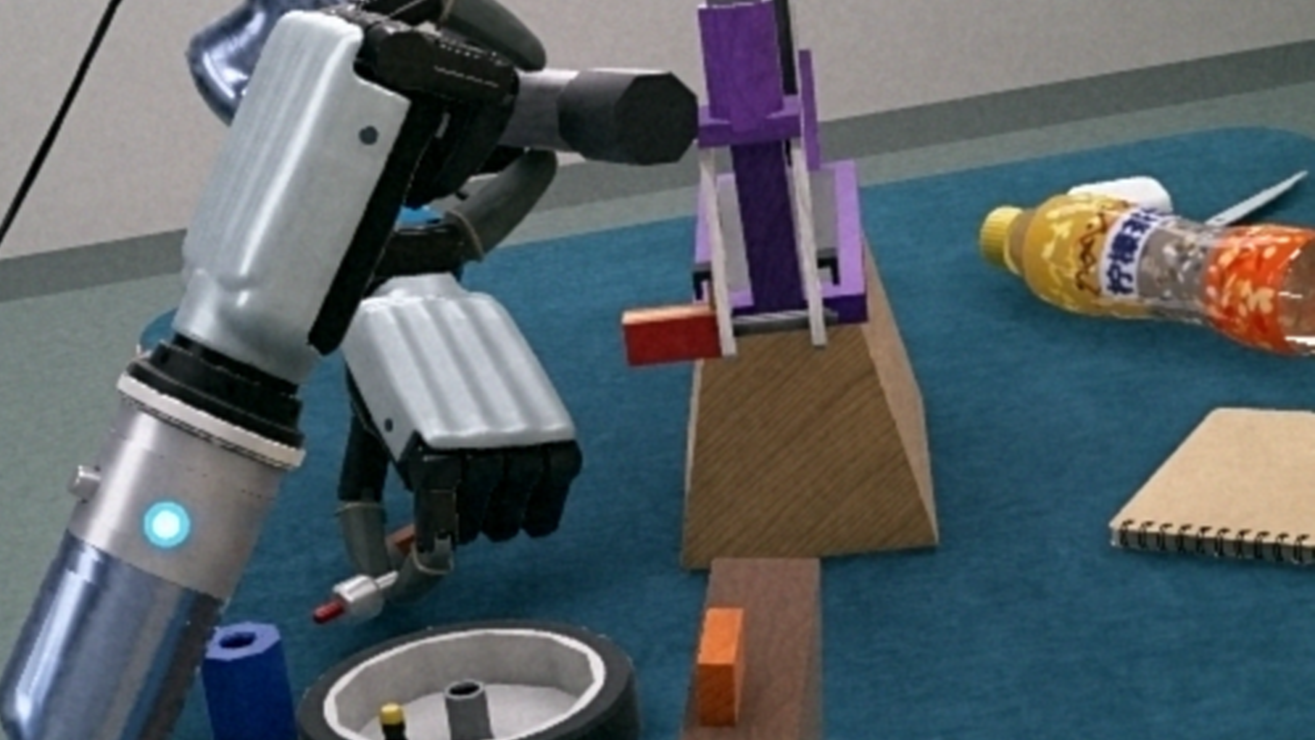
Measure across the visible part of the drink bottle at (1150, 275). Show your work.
Real size ≈ 5.5 cm
Edge pixels: (1143, 318), (1161, 210)
Size in pixels = √((1161 - 1143)² + (318 - 210)²) = 109 px
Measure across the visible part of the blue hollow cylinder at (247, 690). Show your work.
Real size ≈ 3.7 cm
Edge pixels: (203, 698), (289, 683)
Size in pixels = √((289 - 203)² + (698 - 683)²) = 87 px
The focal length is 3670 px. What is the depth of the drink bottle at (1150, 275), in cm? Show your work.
Distance = focal length · real size / size in pixels = 3670 · 5.5 / 109 = 185.2 cm
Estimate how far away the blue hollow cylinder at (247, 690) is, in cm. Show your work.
Distance = focal length · real size / size in pixels = 3670 · 3.7 / 87 = 156.1 cm
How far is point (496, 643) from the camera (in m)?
1.55
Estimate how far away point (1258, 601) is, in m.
1.54
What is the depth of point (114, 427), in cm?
115.5
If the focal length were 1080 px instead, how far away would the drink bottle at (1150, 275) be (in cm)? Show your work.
Distance = focal length · real size / size in pixels = 1080 · 5.5 / 109 = 54.5 cm
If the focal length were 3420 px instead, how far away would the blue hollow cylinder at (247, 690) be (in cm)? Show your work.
Distance = focal length · real size / size in pixels = 3420 · 3.7 / 87 = 145.4 cm
